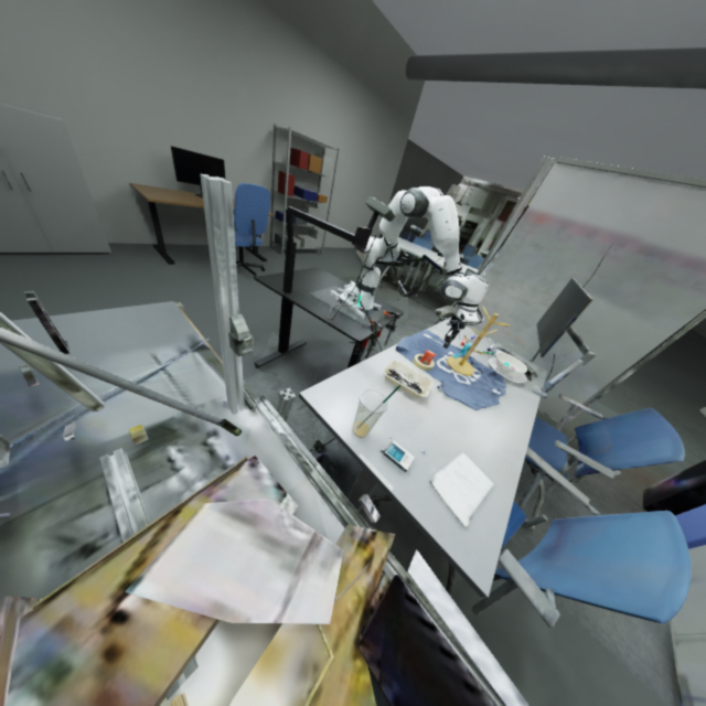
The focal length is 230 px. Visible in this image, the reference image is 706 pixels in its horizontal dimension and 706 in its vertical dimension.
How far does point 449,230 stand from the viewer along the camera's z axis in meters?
0.913

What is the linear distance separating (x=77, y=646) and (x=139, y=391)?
0.356 m

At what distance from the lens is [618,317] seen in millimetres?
1653

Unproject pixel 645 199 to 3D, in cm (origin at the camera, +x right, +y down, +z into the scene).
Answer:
(184.2, -96.8, 142.9)

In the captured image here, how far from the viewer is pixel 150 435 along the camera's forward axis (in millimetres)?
638

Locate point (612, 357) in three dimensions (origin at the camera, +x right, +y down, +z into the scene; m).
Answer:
(1.982, 0.038, 1.733)

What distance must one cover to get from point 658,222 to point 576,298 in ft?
2.704

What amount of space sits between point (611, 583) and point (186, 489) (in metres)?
1.120

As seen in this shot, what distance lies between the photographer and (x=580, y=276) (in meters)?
1.718

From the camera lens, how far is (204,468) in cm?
60.3

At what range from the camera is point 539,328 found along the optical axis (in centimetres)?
165.5

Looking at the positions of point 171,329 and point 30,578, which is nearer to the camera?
point 30,578

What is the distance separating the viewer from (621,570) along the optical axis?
62.3 cm

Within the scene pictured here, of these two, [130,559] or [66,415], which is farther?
[66,415]

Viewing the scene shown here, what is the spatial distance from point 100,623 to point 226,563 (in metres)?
0.163

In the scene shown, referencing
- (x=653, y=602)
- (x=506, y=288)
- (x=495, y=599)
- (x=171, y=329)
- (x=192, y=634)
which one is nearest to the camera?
(x=192, y=634)

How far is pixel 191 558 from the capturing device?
0.407 meters
